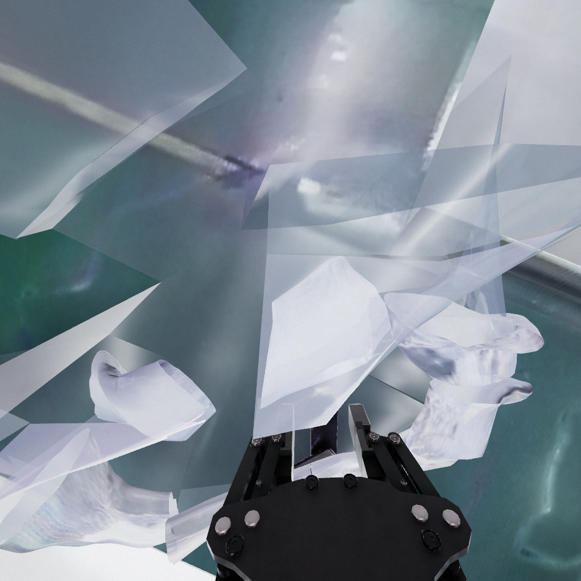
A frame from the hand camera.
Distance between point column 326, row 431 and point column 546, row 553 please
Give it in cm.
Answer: I'd say 17.3 cm.
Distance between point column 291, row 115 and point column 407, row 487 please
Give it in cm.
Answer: I'd say 23.2 cm.
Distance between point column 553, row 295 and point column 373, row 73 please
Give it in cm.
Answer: I'd say 20.6 cm.
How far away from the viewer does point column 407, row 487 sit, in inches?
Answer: Roughly 4.4 in.
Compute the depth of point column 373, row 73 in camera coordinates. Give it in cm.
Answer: 19.2 cm from the camera.
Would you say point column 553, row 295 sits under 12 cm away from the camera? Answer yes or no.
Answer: no
